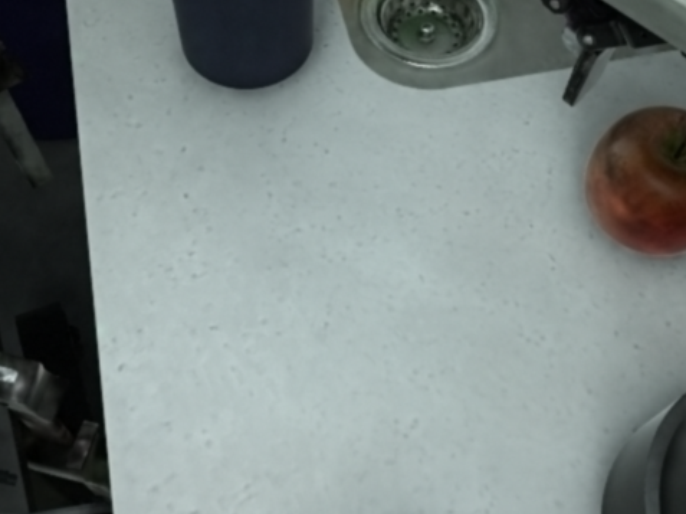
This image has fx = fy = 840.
Query: Tell me how far into the scene the red apple seen at (675, 192) sits, measured from the camera. Give it in inches.
Result: Roughly 13.9 inches
Query: Which lies at the greater depth: the dark blue bottle seen at (230, 19) or pixel (19, 29)?
Result: Pixel (19, 29)
Query: checking depth order, pixel (33, 232) or pixel (646, 233) nearer the camera?
Result: Pixel (646, 233)
Query: Depth estimate for pixel (657, 51), please. Give it in inches.
Result: Roughly 25.2 inches
Query: Tell me the distance from the viewpoint to pixel (20, 131). Give it in inches.
Result: Roughly 24.6 inches
